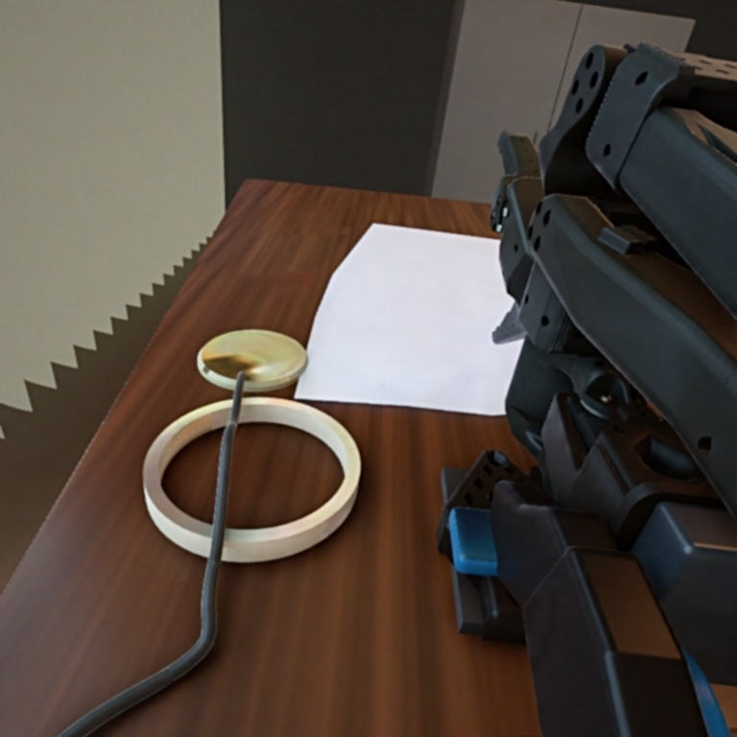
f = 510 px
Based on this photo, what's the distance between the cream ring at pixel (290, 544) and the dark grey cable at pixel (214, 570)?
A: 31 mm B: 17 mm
A: 31 mm

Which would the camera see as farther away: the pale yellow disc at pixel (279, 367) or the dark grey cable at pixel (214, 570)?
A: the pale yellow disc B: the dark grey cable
A: the pale yellow disc

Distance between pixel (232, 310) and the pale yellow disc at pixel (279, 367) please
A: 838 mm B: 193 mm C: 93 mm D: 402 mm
C: 93 mm

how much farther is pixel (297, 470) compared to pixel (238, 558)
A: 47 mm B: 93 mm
A: 47 mm

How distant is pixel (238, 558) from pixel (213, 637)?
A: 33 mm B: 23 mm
A: 33 mm

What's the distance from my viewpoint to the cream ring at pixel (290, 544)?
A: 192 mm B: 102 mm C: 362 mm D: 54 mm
A: 192 mm

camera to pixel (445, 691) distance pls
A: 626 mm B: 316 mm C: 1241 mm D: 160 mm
D: 160 mm

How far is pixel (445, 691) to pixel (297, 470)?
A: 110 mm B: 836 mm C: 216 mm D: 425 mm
A: 110 mm

